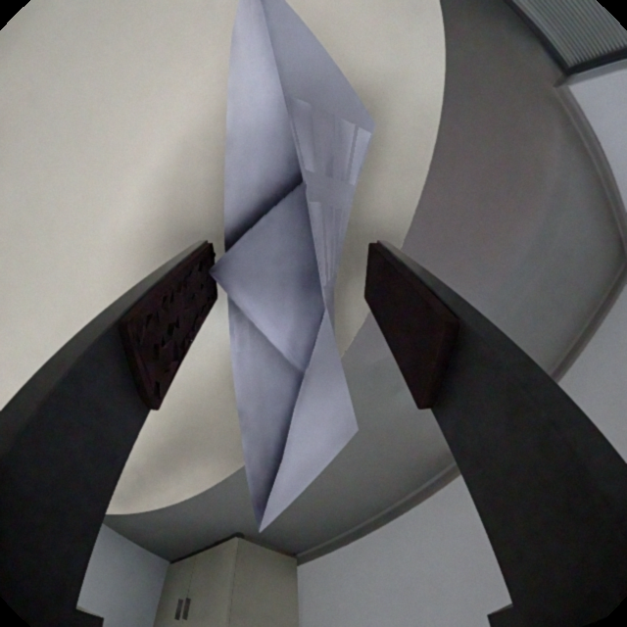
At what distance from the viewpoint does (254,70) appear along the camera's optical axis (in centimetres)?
6.2

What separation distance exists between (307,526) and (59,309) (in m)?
1.530

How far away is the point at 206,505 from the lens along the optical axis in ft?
3.662

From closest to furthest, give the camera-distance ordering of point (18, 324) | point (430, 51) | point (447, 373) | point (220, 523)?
point (447, 373) → point (430, 51) → point (18, 324) → point (220, 523)

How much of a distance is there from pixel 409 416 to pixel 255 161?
1.081 meters

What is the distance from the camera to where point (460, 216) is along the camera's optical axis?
778mm

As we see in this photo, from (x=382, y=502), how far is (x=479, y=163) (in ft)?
4.767

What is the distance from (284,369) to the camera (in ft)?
0.336

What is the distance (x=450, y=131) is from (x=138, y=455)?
39.11 inches

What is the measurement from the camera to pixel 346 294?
0.411 ft

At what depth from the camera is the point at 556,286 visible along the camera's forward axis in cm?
87.2

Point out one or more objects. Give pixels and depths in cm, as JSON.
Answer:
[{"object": "white folded paper boat", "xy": [307, 146], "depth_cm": 5.2}]

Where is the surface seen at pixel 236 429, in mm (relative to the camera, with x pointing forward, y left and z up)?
(145, 41, -63)

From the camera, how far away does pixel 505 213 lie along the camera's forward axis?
778 mm

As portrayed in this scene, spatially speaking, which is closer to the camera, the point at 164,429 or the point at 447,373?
the point at 447,373

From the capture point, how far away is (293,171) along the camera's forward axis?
3.22 inches

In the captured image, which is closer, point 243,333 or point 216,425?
point 243,333

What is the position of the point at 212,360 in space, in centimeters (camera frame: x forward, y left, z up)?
(13.1, 4.8, -2.2)
